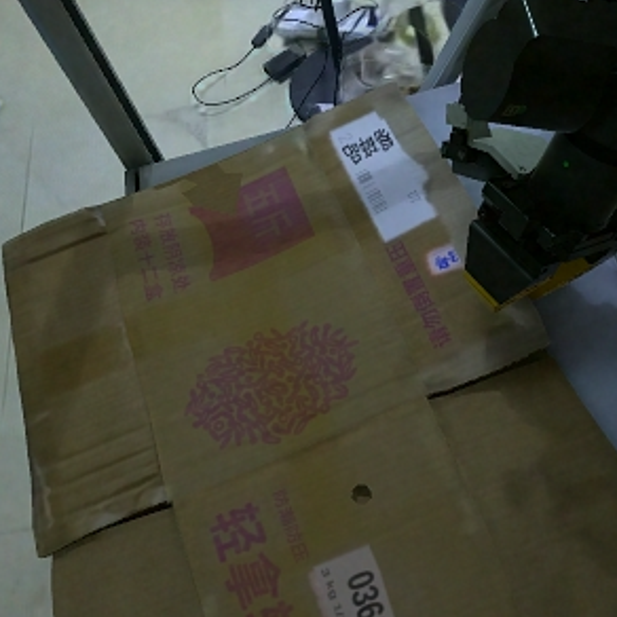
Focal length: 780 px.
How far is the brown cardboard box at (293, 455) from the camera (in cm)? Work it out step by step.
Physical span ≈ 40.0 cm
Opposite edges: (35, 550), (555, 360)
Span in the image = √((555 - 35)² + (550 - 360)²) = 554 px
Depth = focal length × physical span / span in the image = 780 × 40.0 / 554 = 56.3 cm
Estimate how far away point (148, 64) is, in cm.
201.0
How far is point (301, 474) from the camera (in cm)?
55.4
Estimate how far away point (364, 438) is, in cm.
55.9
